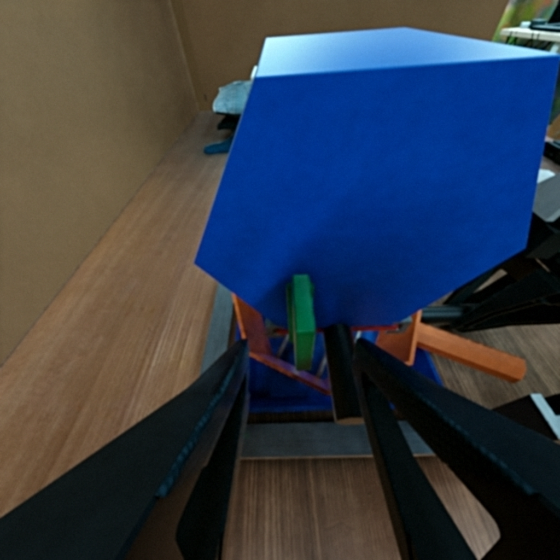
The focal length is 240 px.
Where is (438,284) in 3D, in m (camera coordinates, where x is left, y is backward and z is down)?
(-0.072, -0.107, 0.002)

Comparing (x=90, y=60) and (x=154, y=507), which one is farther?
(x=90, y=60)

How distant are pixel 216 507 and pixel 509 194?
0.401 feet

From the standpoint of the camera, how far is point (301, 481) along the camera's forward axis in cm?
15.7

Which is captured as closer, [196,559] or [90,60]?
[196,559]

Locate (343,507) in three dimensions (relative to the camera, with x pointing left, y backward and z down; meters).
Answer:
(-0.040, -0.148, 0.142)

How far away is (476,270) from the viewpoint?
0.328 feet

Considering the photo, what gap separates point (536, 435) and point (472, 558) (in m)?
0.04

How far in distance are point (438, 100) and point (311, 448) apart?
0.18 metres

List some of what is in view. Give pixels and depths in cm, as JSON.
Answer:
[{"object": "machine", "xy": [435, 201], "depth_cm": 7.5}]

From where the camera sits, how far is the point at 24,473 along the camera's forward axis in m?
0.17

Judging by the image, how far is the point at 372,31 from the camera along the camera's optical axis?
0.10m

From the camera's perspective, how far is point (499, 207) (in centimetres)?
7.7

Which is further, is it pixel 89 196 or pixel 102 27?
pixel 102 27

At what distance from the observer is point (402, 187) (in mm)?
72

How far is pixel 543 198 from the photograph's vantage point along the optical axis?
0.11 metres

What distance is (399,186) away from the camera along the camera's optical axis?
7.1 cm

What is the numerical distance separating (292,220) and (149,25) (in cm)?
70.0
